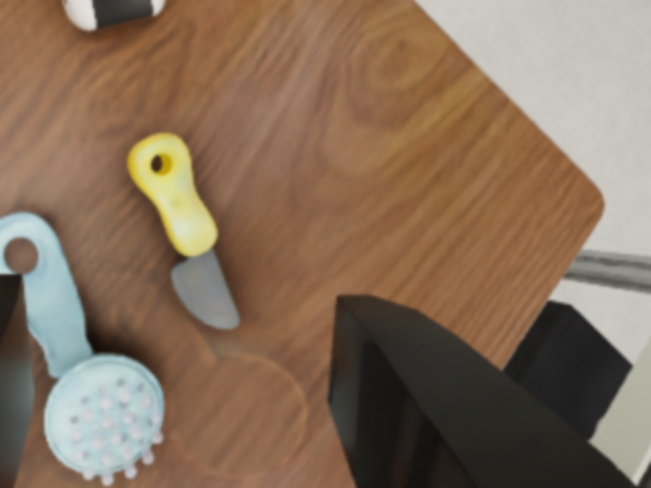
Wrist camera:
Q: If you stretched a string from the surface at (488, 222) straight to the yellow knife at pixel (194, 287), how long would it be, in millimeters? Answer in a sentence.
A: A straight line from the surface at (488, 222) to the yellow knife at pixel (194, 287) would be 141 mm long.
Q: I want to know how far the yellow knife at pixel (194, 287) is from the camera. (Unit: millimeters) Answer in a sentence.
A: Relative to the camera, the yellow knife at pixel (194, 287) sits at a depth of 182 mm.
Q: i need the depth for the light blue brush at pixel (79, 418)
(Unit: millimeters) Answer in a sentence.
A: Seen from the camera, the light blue brush at pixel (79, 418) lies at a depth of 158 mm.
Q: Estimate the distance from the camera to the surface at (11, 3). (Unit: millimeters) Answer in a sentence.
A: The surface at (11, 3) has a depth from the camera of 144 mm.
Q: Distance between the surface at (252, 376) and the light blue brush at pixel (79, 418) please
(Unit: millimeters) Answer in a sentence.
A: The surface at (252, 376) and the light blue brush at pixel (79, 418) sit about 70 mm from each other.
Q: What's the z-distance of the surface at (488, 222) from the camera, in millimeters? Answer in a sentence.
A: The distance from the camera to the surface at (488, 222) comes out to 256 mm.
